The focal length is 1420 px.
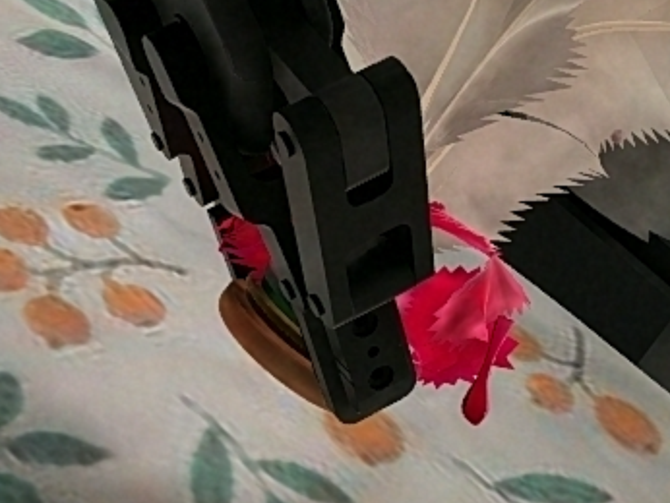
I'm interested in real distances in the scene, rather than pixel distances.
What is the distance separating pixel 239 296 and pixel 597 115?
0.317 feet

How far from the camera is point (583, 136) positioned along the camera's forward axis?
13.92 inches

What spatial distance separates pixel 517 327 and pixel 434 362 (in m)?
0.190

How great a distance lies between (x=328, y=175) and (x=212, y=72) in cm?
4.4

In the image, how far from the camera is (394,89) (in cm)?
25.6

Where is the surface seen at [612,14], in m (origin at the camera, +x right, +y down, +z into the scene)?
(0.066, -0.056, 0.348)

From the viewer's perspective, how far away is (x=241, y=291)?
35.0cm

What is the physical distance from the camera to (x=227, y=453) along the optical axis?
408 millimetres

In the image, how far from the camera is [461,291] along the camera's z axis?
1.015ft

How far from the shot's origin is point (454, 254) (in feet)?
1.851

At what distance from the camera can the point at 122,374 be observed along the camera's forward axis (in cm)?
41.5

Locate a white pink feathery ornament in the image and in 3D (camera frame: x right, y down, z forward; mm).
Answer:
[655,43], at (76, -50, 352)

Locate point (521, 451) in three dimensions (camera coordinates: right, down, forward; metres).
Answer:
(0.062, 0.067, 0.478)

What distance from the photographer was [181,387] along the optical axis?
16.64 inches
